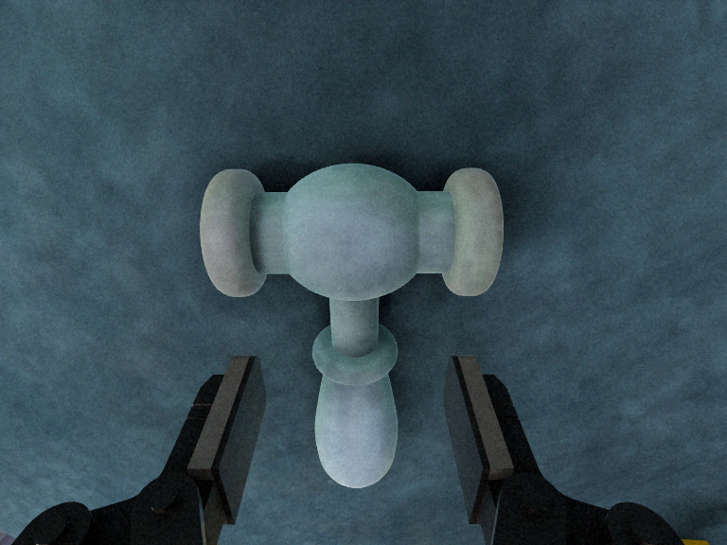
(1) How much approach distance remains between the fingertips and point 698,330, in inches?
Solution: 1.2 in
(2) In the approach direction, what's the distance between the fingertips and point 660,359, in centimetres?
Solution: 3.1 cm
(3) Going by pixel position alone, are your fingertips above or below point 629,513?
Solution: above
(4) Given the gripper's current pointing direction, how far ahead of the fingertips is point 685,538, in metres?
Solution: 0.032 m
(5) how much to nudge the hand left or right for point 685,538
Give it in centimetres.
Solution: 18.0 cm to the right
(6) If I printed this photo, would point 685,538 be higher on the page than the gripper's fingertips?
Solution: no
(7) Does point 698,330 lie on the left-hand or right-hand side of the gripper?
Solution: right
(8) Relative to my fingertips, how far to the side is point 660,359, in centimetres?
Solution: 11.6 cm to the right
